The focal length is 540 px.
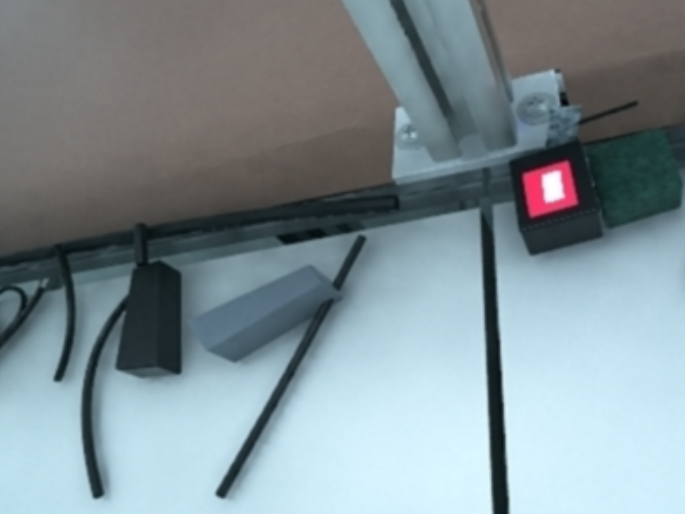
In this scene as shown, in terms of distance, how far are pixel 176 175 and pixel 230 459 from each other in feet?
0.55

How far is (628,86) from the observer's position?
0.703 feet

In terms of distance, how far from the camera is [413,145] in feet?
0.82

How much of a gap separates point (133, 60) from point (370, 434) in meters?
0.34

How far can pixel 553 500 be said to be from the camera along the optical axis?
174 mm

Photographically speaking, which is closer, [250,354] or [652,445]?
[652,445]

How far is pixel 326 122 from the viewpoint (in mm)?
294

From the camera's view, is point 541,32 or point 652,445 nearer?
point 652,445

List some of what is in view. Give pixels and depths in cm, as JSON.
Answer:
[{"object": "grey block", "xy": [217, 330], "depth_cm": 25.0}, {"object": "small black box", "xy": [570, 206], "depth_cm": 19.1}]

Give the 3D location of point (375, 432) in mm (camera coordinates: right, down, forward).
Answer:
(15, 68, 215)

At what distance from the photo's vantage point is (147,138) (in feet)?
1.19

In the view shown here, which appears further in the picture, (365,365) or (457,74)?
(365,365)

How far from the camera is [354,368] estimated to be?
232 millimetres

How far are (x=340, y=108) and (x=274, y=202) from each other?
63 millimetres

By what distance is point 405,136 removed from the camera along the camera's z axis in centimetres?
25.1

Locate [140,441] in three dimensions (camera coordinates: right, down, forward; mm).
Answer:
(-88, 83, 269)

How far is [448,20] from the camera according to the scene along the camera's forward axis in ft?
0.56

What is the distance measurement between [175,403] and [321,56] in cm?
20.5
